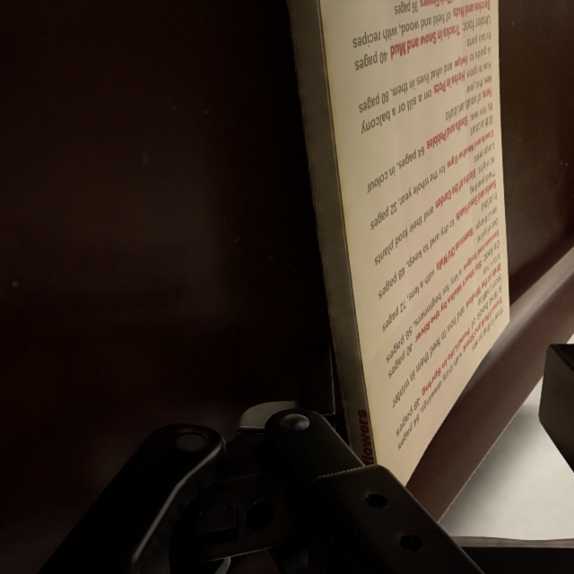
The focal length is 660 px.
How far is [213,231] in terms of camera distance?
13.9cm

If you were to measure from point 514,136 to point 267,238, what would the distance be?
0.19 metres

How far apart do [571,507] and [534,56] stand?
258 millimetres

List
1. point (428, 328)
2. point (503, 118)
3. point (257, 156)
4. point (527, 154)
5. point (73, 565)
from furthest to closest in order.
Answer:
point (527, 154)
point (503, 118)
point (428, 328)
point (257, 156)
point (73, 565)

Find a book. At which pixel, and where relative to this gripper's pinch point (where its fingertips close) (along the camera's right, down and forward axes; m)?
(415,117), offset (-0.003, -0.067, 0.008)

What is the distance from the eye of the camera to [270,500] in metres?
0.12

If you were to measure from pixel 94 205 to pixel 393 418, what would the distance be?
0.10 meters

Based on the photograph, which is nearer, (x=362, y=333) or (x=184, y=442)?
(x=184, y=442)

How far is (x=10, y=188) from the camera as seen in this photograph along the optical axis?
9.8 cm

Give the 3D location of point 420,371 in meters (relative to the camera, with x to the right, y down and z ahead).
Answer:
(0.039, 0.025, 0.193)

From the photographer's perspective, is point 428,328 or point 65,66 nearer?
point 65,66

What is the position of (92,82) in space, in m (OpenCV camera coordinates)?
(-0.031, -0.033, 0.107)

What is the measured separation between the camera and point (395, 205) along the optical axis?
0.557ft

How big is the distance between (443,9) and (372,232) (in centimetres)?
7.4

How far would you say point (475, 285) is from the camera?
0.759 feet

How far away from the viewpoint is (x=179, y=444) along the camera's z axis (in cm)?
11.3

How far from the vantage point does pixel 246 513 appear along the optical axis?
4.57 inches

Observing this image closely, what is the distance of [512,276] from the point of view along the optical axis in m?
0.34
